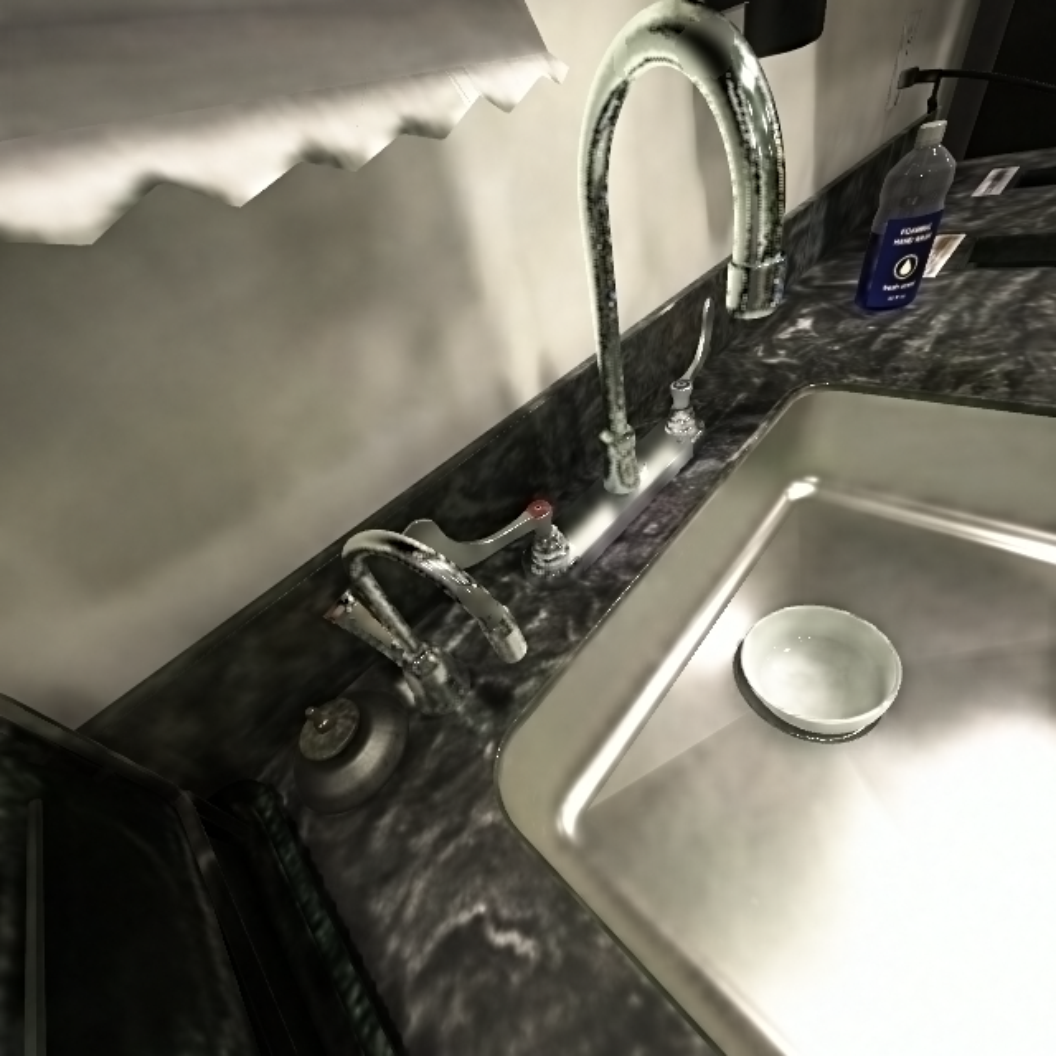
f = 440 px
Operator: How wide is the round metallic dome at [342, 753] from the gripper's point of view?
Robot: It measures about 69 mm.
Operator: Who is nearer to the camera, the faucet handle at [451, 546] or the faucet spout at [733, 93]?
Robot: The faucet spout is the nearer one.
